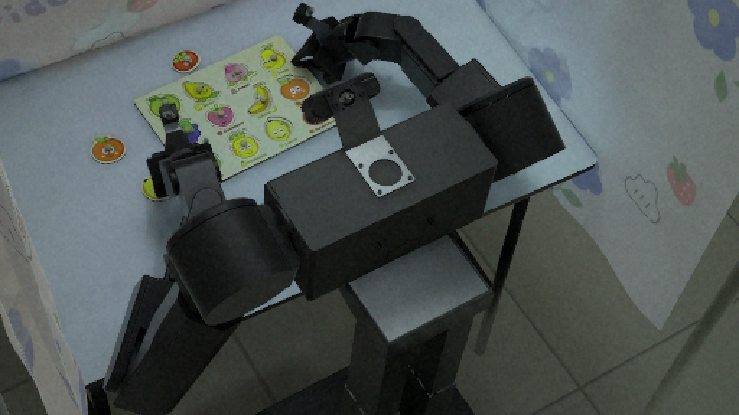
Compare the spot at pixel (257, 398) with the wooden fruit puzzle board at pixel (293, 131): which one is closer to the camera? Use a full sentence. Between the spot at pixel (257, 398) and the wooden fruit puzzle board at pixel (293, 131), the lens is nearest to the wooden fruit puzzle board at pixel (293, 131).
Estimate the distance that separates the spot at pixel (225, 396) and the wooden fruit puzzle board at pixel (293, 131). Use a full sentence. The direct distance between the spot at pixel (225, 396) and the wooden fruit puzzle board at pixel (293, 131) works out to 2.5 ft.
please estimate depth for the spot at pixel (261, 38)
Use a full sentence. The spot at pixel (261, 38) appears at a camera distance of 7.3 ft.
